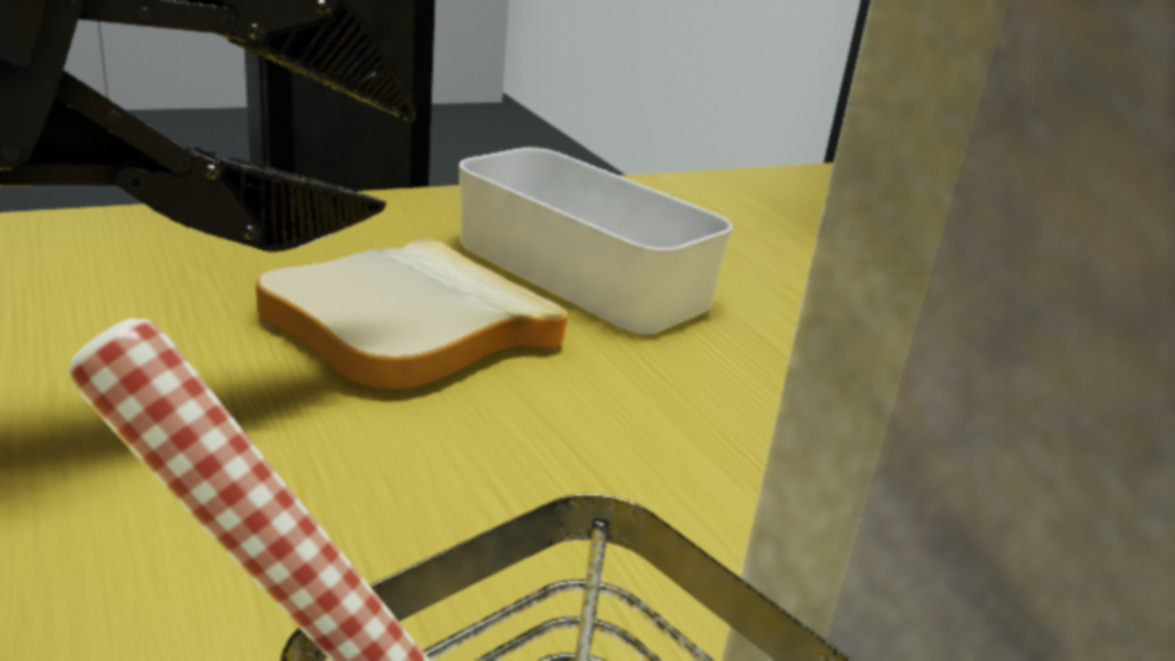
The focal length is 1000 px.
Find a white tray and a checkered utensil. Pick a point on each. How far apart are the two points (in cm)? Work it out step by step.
White tray: at (559, 240), depth ≈ 49.5 cm
Checkered utensil: at (224, 491), depth ≈ 13.8 cm
Gap across the image ≈ 7.6 cm
Depth gap = 49.5 - 13.8 = 35.7 cm
Distance = √(gap across the image² + depth gap²) = √(7.6² + 35.7²) = 36.5 cm
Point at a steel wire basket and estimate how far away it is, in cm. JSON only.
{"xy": [455, 571], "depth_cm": 17.4}
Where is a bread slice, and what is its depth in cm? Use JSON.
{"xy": [418, 335], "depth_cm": 41.7}
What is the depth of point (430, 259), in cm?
50.0
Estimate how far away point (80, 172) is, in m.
0.305
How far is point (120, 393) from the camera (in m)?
0.134
